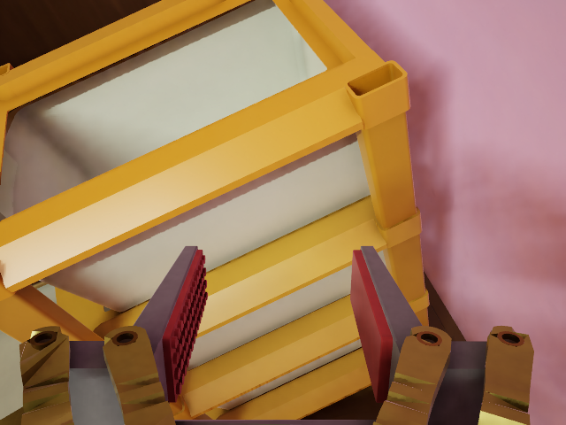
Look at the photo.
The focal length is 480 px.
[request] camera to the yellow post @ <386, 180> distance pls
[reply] 36.7 cm
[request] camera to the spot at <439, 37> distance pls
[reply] 36.8 cm
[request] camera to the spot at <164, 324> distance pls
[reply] 13.1 cm
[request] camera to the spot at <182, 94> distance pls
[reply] 52.7 cm
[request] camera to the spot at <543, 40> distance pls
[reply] 25.0 cm
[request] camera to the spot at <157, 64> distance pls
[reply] 49.9 cm
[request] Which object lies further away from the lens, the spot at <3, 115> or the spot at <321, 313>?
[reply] The spot at <321, 313>
